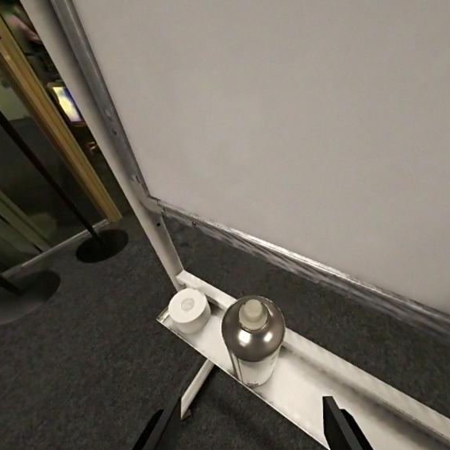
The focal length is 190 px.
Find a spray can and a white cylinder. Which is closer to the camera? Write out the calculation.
Spray can: pixel (248, 341), depth ≈ 16.8 cm
White cylinder: pixel (190, 318), depth ≈ 29.3 cm
Depths: 16.8 < 29.3
Closer to the camera: spray can
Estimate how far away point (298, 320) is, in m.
0.991
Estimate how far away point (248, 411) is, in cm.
73.6
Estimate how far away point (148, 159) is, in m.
0.179
